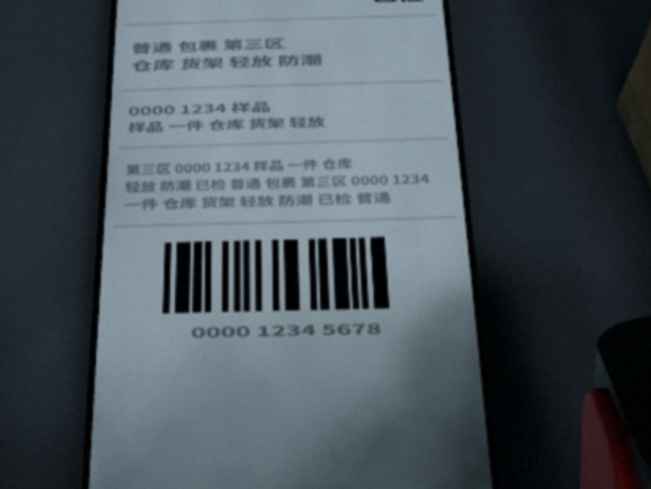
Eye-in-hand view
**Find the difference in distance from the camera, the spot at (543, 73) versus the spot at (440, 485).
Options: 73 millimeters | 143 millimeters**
73 millimeters

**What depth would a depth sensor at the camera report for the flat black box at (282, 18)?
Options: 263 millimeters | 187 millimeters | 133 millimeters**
263 millimeters

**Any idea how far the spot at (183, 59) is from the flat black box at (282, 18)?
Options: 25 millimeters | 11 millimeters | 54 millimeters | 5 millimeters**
25 millimeters

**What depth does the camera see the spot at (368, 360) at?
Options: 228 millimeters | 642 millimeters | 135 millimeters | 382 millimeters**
228 millimeters

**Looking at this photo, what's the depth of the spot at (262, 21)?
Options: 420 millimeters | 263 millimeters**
263 millimeters

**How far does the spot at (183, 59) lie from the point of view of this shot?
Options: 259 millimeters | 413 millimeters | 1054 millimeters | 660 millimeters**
259 millimeters

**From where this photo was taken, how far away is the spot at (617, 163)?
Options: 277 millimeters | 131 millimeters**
277 millimeters

